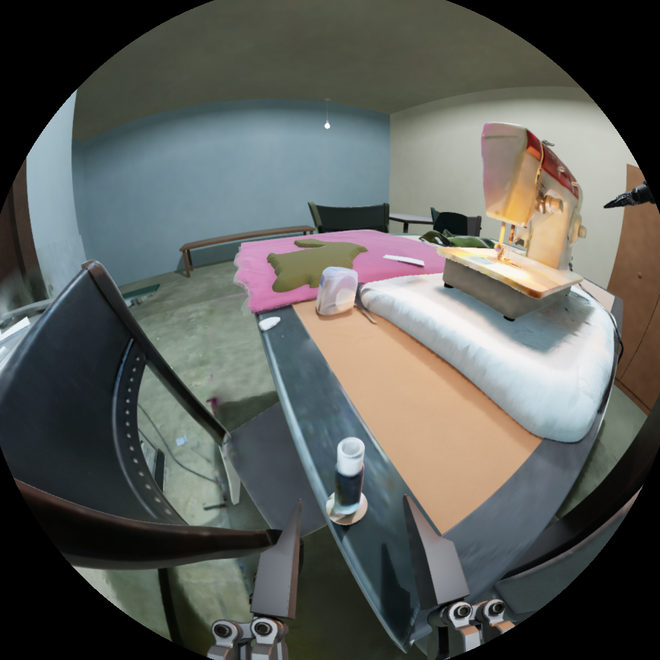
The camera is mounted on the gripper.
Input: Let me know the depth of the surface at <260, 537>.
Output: 19.9cm
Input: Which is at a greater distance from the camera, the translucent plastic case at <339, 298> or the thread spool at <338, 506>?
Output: The translucent plastic case
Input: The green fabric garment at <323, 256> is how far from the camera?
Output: 53.6cm
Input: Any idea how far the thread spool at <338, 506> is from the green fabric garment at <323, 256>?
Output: 50.4cm
